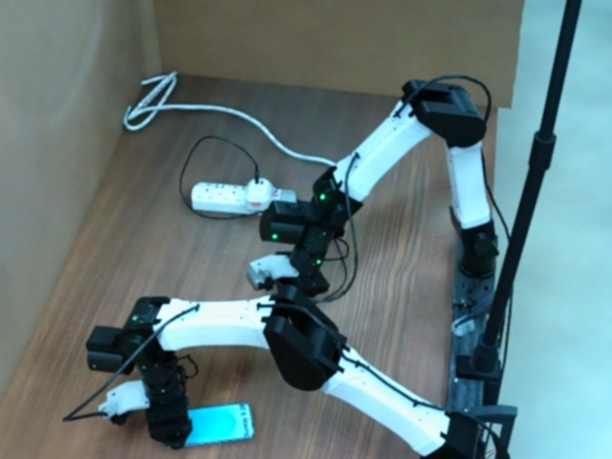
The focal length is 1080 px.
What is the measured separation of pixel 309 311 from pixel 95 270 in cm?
66.0

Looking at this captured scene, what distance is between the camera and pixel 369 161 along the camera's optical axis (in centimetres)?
176.9

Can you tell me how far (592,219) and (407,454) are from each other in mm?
1753

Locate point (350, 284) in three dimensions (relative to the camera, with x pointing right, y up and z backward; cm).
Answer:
(7.3, -9.1, -178.8)

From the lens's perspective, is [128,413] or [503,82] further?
[503,82]

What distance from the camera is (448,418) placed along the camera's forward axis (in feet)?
5.200

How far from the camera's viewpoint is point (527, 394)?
2794 mm

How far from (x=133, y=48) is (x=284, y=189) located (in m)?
0.486

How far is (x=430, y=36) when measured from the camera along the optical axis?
236.6 centimetres

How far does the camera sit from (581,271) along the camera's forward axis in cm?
313.6

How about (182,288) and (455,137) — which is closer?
(455,137)

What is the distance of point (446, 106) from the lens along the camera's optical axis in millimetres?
1722

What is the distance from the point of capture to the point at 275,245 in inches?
83.00

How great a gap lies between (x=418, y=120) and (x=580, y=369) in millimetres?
1391

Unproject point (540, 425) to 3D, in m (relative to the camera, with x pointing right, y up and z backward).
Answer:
(0.590, -0.491, -2.722)

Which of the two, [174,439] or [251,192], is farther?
[251,192]

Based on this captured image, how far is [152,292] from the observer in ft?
6.586
